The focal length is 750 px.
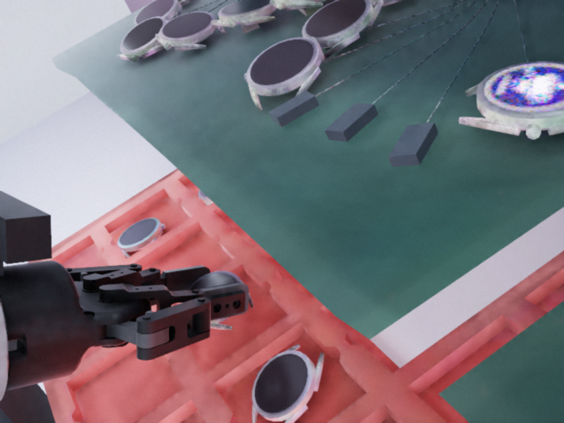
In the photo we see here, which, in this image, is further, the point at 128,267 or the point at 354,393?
the point at 128,267

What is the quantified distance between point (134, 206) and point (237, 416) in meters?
0.350

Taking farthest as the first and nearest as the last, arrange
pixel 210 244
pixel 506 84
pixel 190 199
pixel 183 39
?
pixel 190 199
pixel 210 244
pixel 183 39
pixel 506 84

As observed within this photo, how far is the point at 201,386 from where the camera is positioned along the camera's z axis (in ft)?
1.664

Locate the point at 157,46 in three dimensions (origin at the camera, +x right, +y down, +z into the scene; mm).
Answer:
(-102, -135, 617)

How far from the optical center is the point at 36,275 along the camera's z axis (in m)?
0.455

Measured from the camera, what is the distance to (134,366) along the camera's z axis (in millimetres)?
574

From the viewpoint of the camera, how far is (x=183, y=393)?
0.509 meters

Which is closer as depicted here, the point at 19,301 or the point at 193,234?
the point at 19,301

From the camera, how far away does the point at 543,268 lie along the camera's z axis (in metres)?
0.465

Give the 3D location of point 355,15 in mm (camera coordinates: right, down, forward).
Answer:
(44, -118, 454)

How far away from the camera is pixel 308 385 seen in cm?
45.6

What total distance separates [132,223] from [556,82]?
1.810 ft

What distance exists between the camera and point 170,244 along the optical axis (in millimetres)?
696

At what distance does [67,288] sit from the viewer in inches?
17.98

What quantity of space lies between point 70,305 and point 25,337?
1.26 inches

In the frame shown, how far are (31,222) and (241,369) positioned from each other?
178mm
